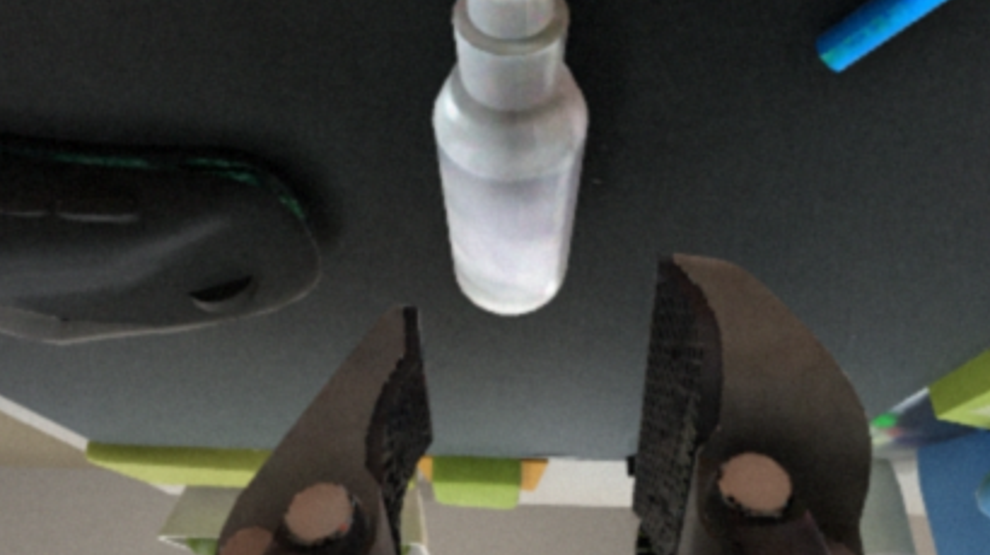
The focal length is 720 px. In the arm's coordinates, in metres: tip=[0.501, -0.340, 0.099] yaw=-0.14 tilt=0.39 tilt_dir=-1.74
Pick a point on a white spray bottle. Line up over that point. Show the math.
White spray bottle: at (513, 138)
Going straight down, the gripper lands at: (535, 208)
Error right in the picture ≈ -0.004 m
Error up in the picture ≈ 0.020 m
Picture right, in the arm's axes = (cos(yaw), sin(yaw)) = (cos(-0.14), sin(-0.14)) = (0.990, -0.140)
Picture up, in the arm's axes = (-sin(yaw), cos(yaw)) = (0.140, 0.990)
Move = error right · picture right + error up · picture up = -0.004 · (0.990, -0.140) + 0.020 · (0.140, 0.990) = (-0.001, 0.020) m
Target = tip + move = (0.501, -0.340) + (-0.001, 0.020) = (0.500, -0.320) m
Distance to move = √((-0.001)² + 0.020²) = 0.02002 m
Lined up to begin with (within 0.02 m)? 0.02002 ≥ 0.02, so no
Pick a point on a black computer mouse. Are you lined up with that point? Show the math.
Black computer mouse: at (8, 235)
Going straight down, the gripper lands at: (535, 208)
Error right in the picture ≈ -0.120 m
Error up in the picture ≈ -0.013 m
Picture right, in the arm's axes = (cos(yaw), sin(yaw)) = (cos(-0.14), sin(-0.14)) = (0.990, -0.140)
Picture up, in the arm's axes = (-sin(yaw), cos(yaw)) = (0.140, 0.990)
Move = error right · picture right + error up · picture up = -0.120 · (0.990, -0.140) + (-0.013) · (0.140, 0.990) = (-0.121, 0.004) m
Target = tip + move = (0.501, -0.340) + (-0.121, 0.004) = (0.380, -0.336) m
Distance to move = √((-0.121)² + 0.004²) = 0.121 m
Lined up (within 0.02 m)? 0.121 ≥ 0.02, so no
